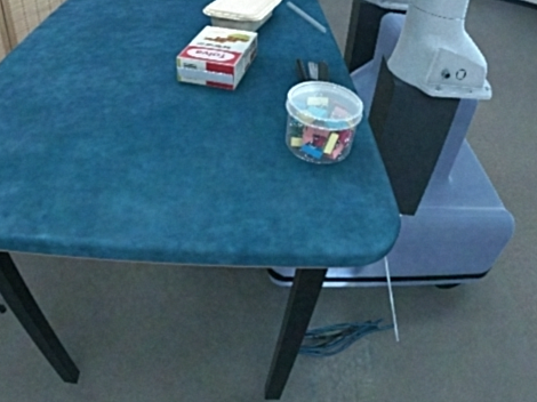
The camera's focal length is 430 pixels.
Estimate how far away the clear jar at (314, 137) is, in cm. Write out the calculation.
Physical size ≈ 8.9 cm
Endpoints: (286, 133), (351, 143)
Apparent size = √((351 − 286)² + (143 − 133)²) = 66 px
Distance from the camera = focal length × physical size / apparent size = 430 × 8.9 / 66 = 58.0 cm
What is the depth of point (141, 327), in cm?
116.4
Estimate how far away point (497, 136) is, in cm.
192.2
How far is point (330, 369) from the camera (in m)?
1.07
